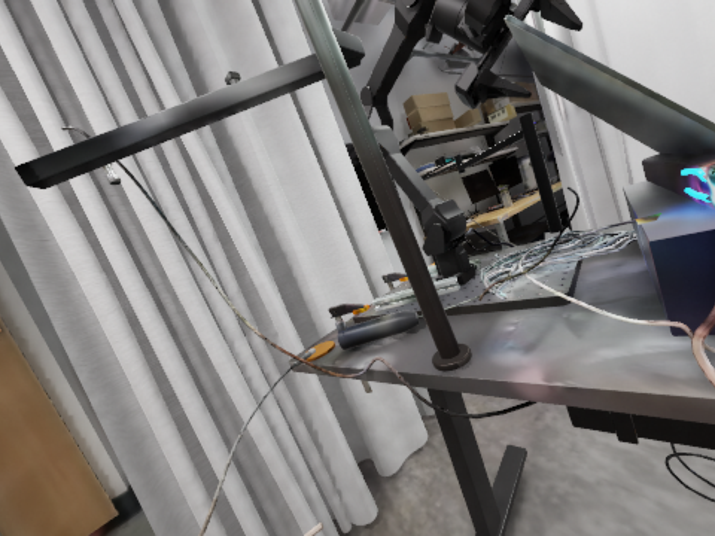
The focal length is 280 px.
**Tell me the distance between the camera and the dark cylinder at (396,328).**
Around 48.4 cm.

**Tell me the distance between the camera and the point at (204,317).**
Around 88.8 cm.

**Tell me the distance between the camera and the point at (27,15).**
Around 89.3 cm.

